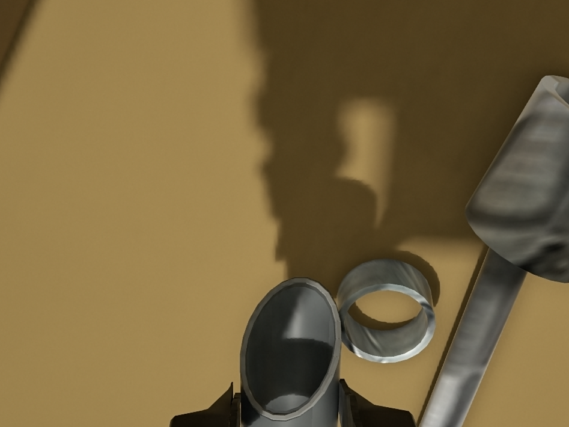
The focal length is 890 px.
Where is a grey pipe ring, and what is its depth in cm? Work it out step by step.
Location: (374, 280)
Opposite edges: (378, 259), (393, 362)
Apparent size = √((393 - 378)² + (362 - 259)²) = 104 px
Actual size ≈ 2.8 cm
Depth = focal length × actual size / apparent size = 890 × 2.8 / 104 = 24.0 cm
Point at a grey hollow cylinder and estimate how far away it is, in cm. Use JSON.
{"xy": [566, 223], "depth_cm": 19.2}
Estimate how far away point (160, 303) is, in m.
0.25
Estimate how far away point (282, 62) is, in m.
0.21
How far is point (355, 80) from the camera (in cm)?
21.4
